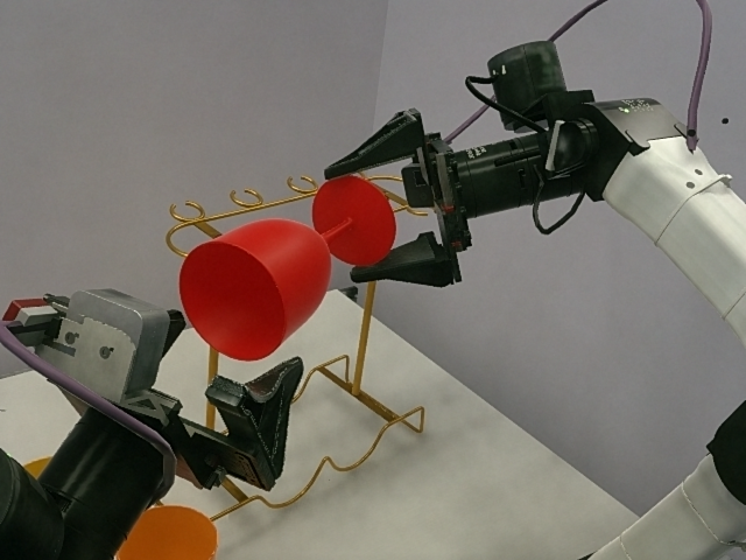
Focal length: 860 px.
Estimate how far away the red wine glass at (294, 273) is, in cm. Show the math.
Physical size: about 6.9 cm
Edge pixels: (268, 219), (314, 312)
Size in pixels = sqrt((314 - 268)^2 + (312 - 219)^2) = 104 px
Depth = focal length * physical size / size in pixels = 860 * 6.9 / 104 = 57.1 cm
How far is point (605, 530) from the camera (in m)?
1.009
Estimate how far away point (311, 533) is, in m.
0.952
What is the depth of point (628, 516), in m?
1.035
